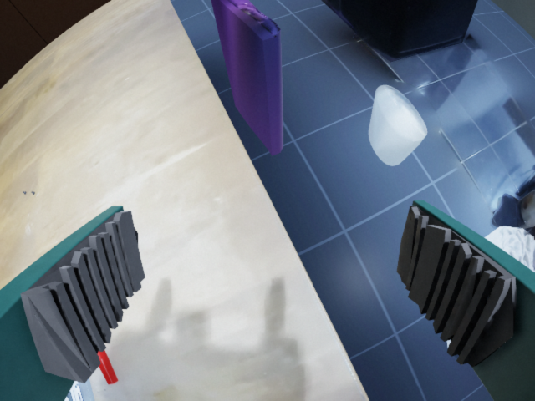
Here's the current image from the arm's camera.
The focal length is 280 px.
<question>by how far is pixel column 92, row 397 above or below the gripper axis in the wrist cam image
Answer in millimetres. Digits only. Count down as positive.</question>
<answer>222</answer>
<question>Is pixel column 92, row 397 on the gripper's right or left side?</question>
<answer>left</answer>
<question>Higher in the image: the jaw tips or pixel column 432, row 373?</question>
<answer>the jaw tips</answer>
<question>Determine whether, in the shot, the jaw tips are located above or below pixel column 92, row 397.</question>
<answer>above</answer>
